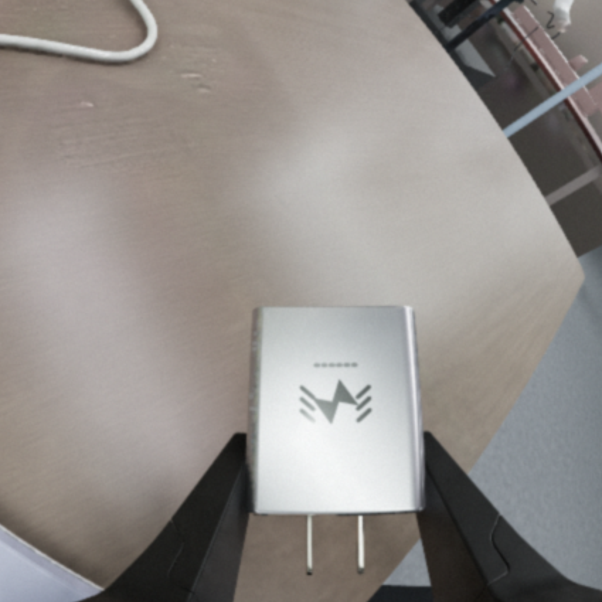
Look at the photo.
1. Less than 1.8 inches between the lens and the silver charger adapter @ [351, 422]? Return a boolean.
false
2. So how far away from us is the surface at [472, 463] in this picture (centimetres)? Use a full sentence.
The surface at [472, 463] has a depth from the camera of 31.0 centimetres.
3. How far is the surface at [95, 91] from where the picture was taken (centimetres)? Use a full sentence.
The distance from the camera to the surface at [95, 91] is 23.5 centimetres.
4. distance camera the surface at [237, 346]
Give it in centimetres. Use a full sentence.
In camera coordinates, the surface at [237, 346] has a depth of 23.2 centimetres.
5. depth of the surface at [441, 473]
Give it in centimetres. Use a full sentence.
The camera is separated from the surface at [441, 473] by 10.0 centimetres.
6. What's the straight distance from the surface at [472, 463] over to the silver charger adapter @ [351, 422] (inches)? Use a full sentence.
The vector from the surface at [472, 463] to the silver charger adapter @ [351, 422] has a length of 9.7 inches.
